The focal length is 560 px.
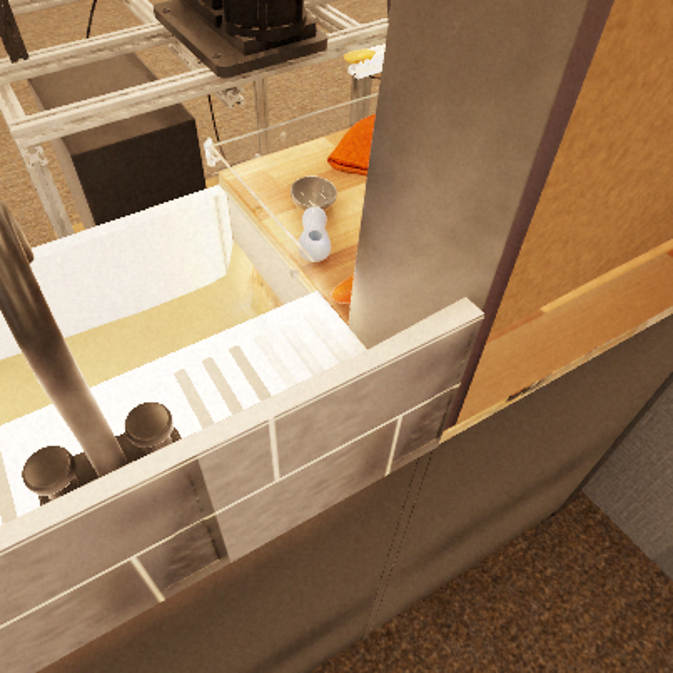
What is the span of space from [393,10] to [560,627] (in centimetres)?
77.3

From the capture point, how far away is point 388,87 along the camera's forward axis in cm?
22.7

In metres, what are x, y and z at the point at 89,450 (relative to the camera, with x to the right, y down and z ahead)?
(-0.116, 0.053, 0.254)

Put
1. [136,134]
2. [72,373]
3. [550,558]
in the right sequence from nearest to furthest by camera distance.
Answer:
[72,373] → [136,134] → [550,558]

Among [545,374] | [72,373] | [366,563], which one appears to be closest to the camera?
[72,373]

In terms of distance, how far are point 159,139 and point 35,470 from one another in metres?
0.533

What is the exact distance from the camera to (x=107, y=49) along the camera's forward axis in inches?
25.05

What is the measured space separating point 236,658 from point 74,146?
0.571 meters

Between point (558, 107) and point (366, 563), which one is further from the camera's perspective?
point (366, 563)

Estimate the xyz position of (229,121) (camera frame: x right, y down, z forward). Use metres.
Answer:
(-0.299, -0.596, 1.532)

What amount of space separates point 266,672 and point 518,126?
546 mm

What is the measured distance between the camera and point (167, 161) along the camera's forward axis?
70.3cm

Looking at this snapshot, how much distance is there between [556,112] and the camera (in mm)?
172

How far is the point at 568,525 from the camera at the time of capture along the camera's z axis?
834 millimetres

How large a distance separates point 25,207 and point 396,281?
1.271 metres

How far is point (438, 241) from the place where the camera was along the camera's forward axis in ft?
0.795

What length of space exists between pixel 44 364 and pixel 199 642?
0.252 m

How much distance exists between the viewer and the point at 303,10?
1.884ft

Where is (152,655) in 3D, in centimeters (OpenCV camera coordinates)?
(-11.3, 19.5, 33.4)

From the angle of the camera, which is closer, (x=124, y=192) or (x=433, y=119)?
(x=433, y=119)

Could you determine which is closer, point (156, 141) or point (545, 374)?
point (545, 374)

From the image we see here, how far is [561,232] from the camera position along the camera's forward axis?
0.318 metres

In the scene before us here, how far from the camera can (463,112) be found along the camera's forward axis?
0.200 m
